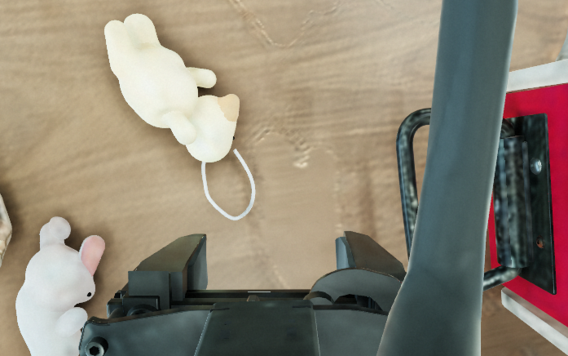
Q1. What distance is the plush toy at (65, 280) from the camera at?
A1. 246 millimeters.

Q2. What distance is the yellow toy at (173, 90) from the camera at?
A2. 231 millimeters.

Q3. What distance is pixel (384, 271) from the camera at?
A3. 141 millimeters.

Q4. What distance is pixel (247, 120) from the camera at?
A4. 266 millimeters.

